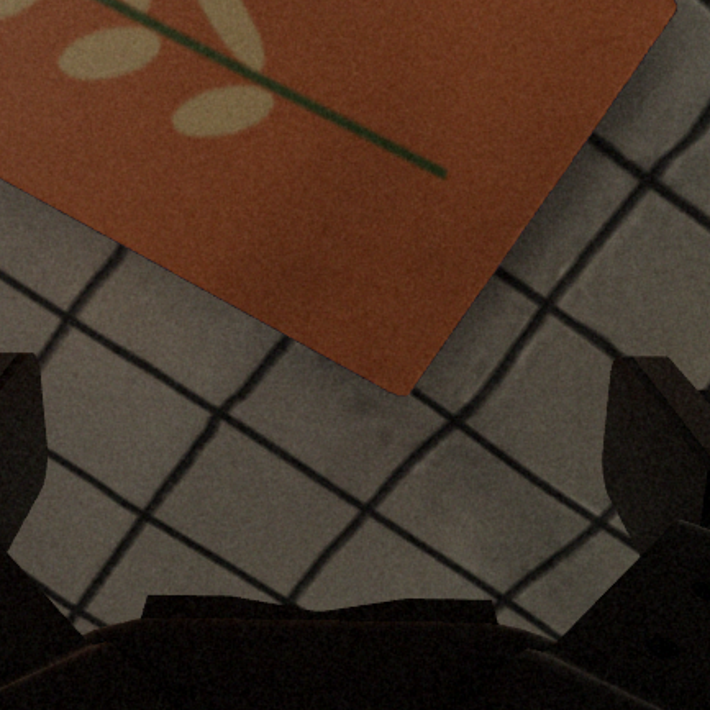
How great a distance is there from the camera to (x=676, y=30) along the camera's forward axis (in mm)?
221

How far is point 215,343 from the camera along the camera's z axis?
0.828 ft

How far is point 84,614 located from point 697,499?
8.47 inches

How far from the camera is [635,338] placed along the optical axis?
0.249 metres

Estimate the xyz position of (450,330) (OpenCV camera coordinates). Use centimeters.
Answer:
(1.9, -0.5, 19.8)

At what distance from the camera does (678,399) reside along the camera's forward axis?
5.09 inches

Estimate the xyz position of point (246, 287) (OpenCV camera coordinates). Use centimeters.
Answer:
(-2.2, -1.3, 19.4)

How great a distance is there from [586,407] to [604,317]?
0.076 feet

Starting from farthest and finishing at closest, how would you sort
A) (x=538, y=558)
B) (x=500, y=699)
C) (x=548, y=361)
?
(x=538, y=558), (x=548, y=361), (x=500, y=699)

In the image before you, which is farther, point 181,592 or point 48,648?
point 181,592

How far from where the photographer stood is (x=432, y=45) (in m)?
0.176

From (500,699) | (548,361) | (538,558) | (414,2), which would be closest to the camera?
(500,699)

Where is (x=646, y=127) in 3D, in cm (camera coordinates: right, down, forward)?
(6.8, -5.3, 23.0)

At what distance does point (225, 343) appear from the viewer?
0.252 meters

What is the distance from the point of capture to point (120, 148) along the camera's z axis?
183 millimetres

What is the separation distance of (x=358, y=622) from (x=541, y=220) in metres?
0.168

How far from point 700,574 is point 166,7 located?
136mm

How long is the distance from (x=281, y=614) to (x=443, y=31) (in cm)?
12.2

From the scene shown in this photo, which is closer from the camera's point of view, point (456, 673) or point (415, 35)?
point (456, 673)

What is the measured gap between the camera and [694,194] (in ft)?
0.776

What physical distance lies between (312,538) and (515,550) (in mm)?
55

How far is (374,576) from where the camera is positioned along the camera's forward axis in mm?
280

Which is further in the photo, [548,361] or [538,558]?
[538,558]
